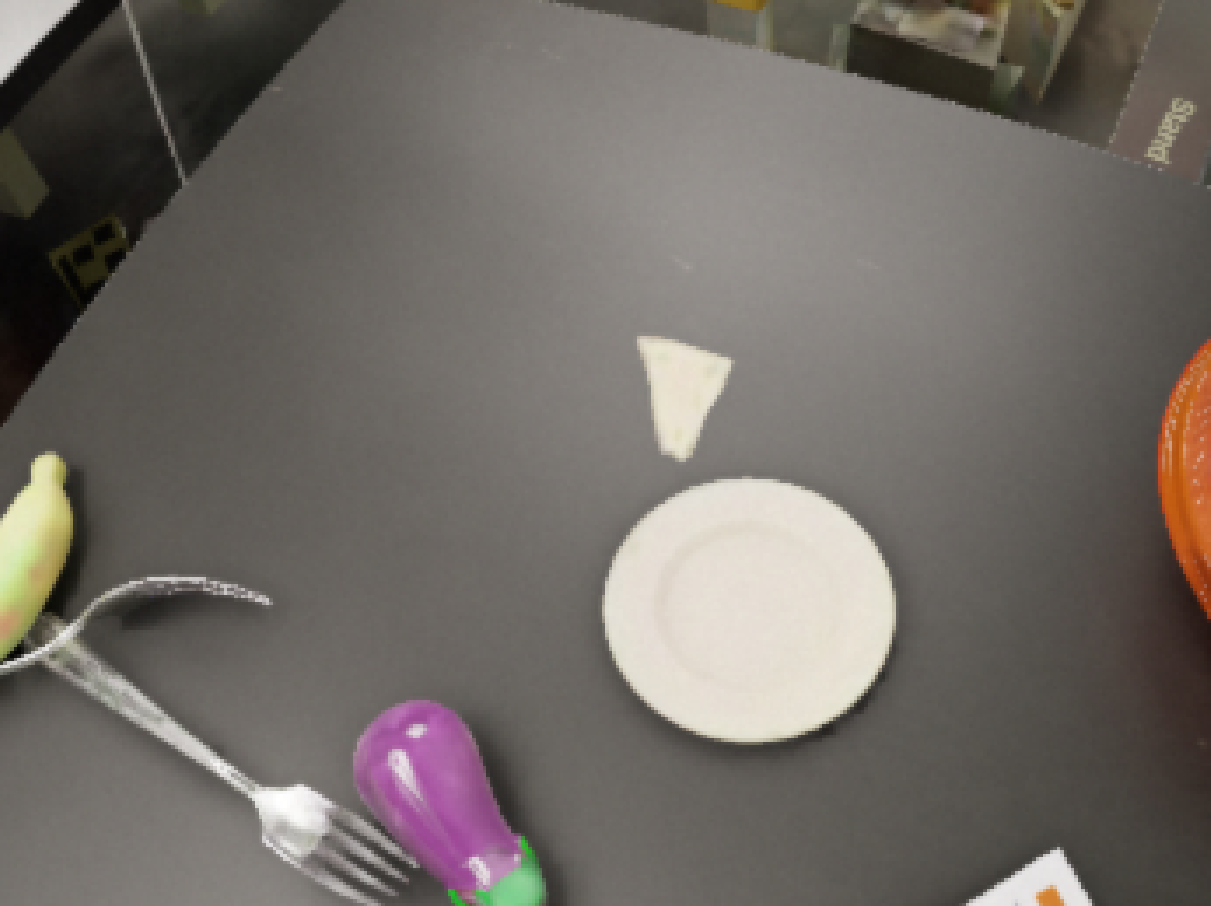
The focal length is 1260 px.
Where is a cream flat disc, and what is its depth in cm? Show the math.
Position in the image: (757, 631)
Endpoints: (606, 610), (895, 610)
Size in pixels = 895 − 606 = 289 px
True size ≈ 9.6 cm
Distance from the camera = focal length × true size / size in pixels = 1260 × 9.6 / 289 = 41.9 cm
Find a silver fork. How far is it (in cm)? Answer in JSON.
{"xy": [281, 809], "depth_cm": 38.8}
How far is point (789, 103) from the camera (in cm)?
53.3
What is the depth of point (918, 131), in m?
0.53
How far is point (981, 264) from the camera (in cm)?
49.1
